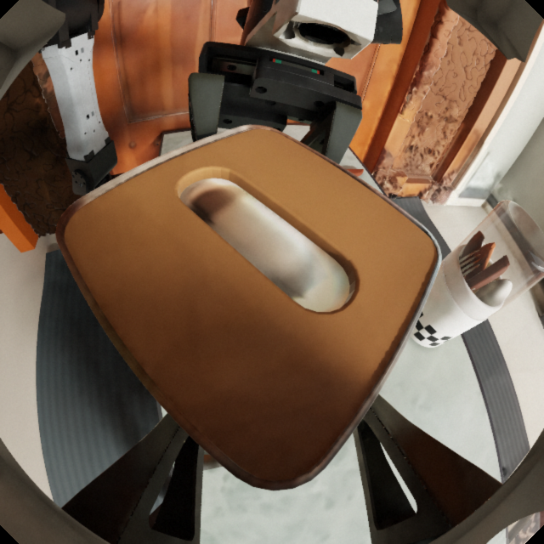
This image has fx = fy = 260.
In camera coordinates, point <297, 27> has a depth of 2.7 inches.
The estimated depth of point <142, 297> from the camera is 2.5 inches.
A straight line from point <364, 432> to the tissue box lid at <216, 376> would be 2.5 inches long.
From the lens, the tissue box lid at <216, 376> is about 2.2 inches away.
